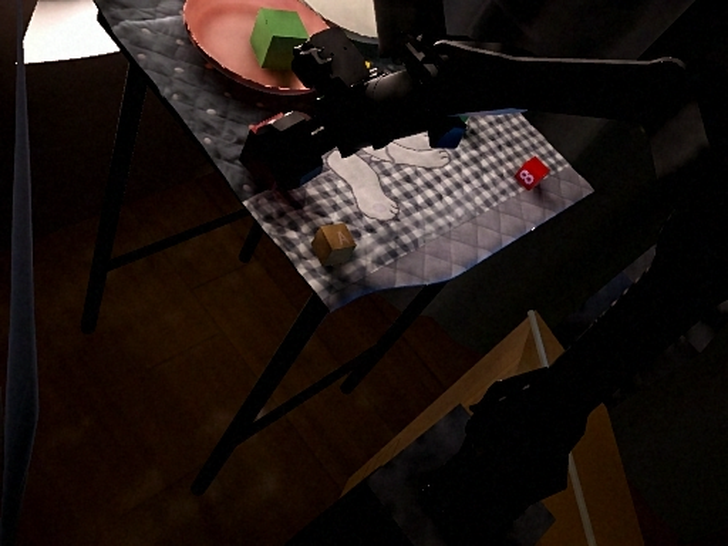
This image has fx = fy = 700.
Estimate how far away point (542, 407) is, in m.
0.513
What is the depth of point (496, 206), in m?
0.895
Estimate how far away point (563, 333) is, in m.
1.029
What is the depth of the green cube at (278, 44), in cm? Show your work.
Real size ≈ 7.0 cm
Edge pixels: (276, 69), (282, 10)
Size in the image = √((282 - 276)² + (69 - 10)²) = 59 px
Depth = focal length · real size / size in the image = 700 · 7.0 / 59 = 83.1 cm
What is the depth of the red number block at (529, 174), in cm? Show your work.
Real size ≈ 3.9 cm
Edge pixels: (521, 184), (541, 162)
Size in the image = √((541 - 521)² + (184 - 162)²) = 30 px
Depth = focal length · real size / size in the image = 700 · 3.9 / 30 = 91.0 cm
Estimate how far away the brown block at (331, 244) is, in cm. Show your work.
Real size ≈ 4.1 cm
Edge pixels: (315, 252), (351, 235)
Size in the image = √((351 - 315)² + (252 - 235)²) = 40 px
Depth = focal length · real size / size in the image = 700 · 4.1 / 40 = 71.7 cm
